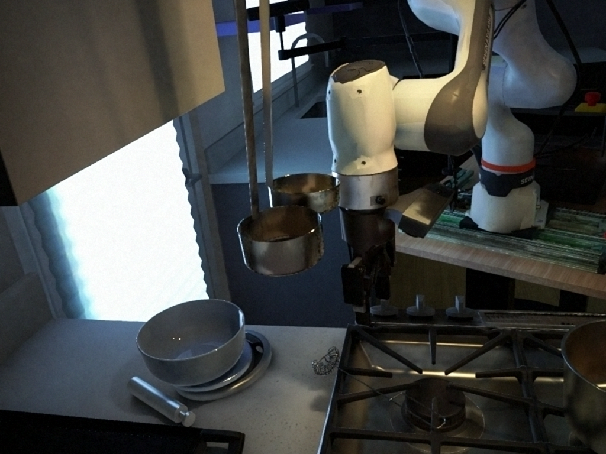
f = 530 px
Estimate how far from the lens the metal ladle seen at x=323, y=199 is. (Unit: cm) around 46.2 centimetres
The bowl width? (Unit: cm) around 17.5 centimetres
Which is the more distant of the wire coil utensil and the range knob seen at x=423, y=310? the range knob
